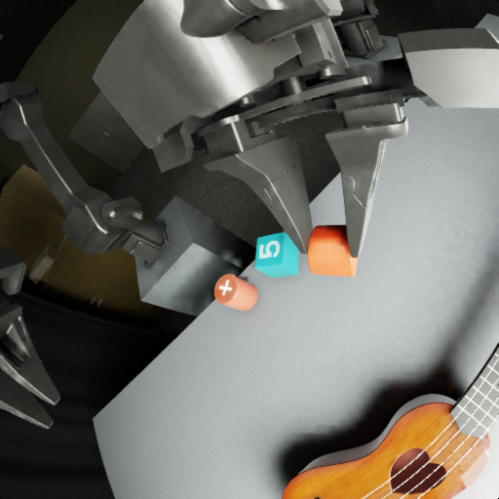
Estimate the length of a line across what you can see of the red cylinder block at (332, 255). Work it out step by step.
Real size ≈ 3.1 cm
Opposite edges: (332, 225), (332, 275)
Size in pixels = 275 − 225 = 50 px
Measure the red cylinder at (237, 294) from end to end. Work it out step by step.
Real size ≈ 4.2 cm
Opposite edges: (216, 284), (255, 303)
Size in pixels = √((255 − 216)² + (303 − 284)²) = 43 px
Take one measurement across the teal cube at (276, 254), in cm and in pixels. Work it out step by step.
Real size ≈ 4.0 cm
Opposite edges: (276, 233), (276, 276)
Size in pixels = 276 − 233 = 43 px
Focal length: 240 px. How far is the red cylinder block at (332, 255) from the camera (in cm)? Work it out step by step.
Distance = focal length × real size ÷ size in pixels = 240 × 3.1 ÷ 50 = 14.9 cm
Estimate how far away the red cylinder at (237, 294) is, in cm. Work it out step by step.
Distance = focal length × real size ÷ size in pixels = 240 × 4.2 ÷ 43 = 23.4 cm
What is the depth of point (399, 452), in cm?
8.9
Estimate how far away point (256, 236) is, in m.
0.967
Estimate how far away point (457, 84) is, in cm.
3.9
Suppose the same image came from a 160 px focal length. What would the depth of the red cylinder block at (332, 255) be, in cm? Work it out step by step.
Distance = focal length × real size ÷ size in pixels = 160 × 3.1 ÷ 50 = 9.9 cm
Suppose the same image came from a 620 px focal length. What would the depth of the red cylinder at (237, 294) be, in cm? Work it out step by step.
Distance = focal length × real size ÷ size in pixels = 620 × 4.2 ÷ 43 = 60.6 cm
